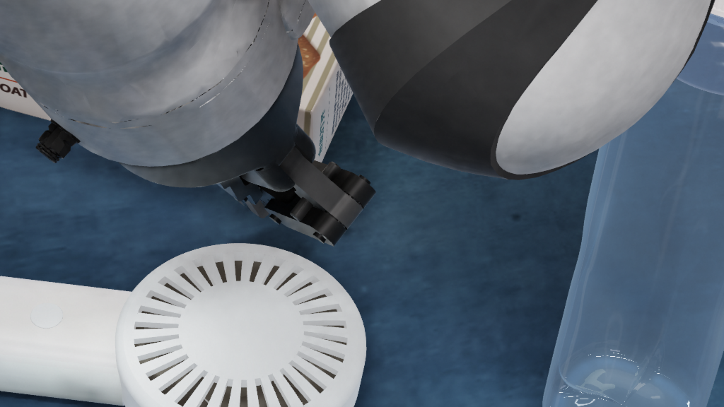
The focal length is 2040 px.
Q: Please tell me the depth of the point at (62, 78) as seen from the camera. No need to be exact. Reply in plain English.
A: Estimated at 0.57 meters.
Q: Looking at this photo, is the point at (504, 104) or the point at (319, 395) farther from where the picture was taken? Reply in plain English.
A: It's the point at (319, 395).
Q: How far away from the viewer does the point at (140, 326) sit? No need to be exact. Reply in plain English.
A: Its depth is about 0.75 meters.
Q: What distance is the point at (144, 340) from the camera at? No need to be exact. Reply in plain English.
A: The camera is 0.74 meters from the point at (144, 340).
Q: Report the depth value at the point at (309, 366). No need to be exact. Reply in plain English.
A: Depth: 0.74 meters.
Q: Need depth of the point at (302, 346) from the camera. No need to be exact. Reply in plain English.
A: Approximately 0.74 meters.
